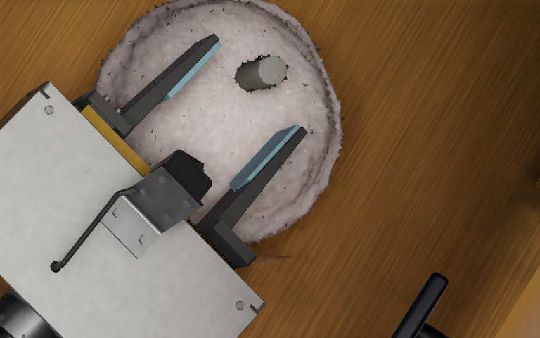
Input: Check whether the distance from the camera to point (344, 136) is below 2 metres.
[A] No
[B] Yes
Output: B
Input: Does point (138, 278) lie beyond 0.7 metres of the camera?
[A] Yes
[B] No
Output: A
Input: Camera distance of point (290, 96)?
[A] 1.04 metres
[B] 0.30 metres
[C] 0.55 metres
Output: A
